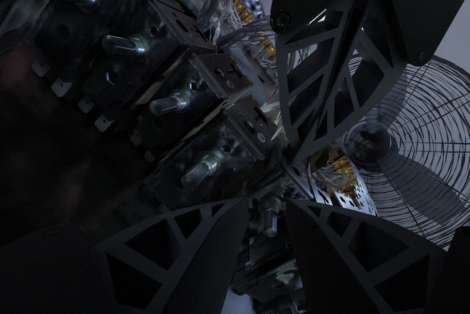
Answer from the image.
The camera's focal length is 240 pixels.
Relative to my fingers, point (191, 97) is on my left.
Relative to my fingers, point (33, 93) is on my left.
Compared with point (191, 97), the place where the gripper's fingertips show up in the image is lower.
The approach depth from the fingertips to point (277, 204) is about 0.6 cm.
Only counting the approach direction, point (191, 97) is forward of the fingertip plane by 0.5 cm.
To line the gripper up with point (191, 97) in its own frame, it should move 3.2 cm to the left and 5.3 cm up.
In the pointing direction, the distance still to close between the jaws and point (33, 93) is 1.0 cm.
